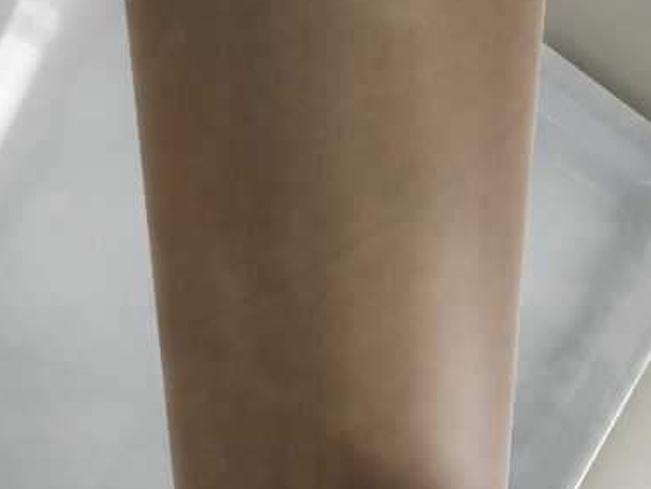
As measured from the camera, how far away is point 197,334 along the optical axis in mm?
73

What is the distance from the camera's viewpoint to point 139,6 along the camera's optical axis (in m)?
0.069

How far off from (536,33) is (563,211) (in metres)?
0.125

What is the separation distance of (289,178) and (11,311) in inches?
4.41

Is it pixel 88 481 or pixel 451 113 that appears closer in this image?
pixel 451 113

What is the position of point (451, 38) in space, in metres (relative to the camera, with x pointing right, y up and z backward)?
(0.012, 0.019, -0.062)

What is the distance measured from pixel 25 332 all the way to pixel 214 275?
0.101 m

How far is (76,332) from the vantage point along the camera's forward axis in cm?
15.3

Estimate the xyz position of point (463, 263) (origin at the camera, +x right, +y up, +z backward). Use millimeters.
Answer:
(15, -2, -70)

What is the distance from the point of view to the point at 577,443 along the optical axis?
0.623 ft

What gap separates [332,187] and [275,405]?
2.5 cm

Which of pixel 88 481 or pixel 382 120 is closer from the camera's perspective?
pixel 382 120

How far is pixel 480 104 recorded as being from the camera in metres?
0.066

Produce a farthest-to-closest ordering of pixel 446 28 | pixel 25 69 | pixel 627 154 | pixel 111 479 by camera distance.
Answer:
pixel 627 154 > pixel 111 479 > pixel 25 69 > pixel 446 28

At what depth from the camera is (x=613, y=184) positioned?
0.189 metres

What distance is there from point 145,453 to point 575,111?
14.3cm

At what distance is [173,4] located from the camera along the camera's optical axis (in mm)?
64

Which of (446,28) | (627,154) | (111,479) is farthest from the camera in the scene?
(627,154)

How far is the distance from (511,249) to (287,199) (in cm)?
2.8

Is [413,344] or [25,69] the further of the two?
[25,69]

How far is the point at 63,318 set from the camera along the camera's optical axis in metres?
0.152

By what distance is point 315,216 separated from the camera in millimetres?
64

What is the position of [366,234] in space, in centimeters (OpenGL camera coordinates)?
(0.4, 0.1, -6.5)
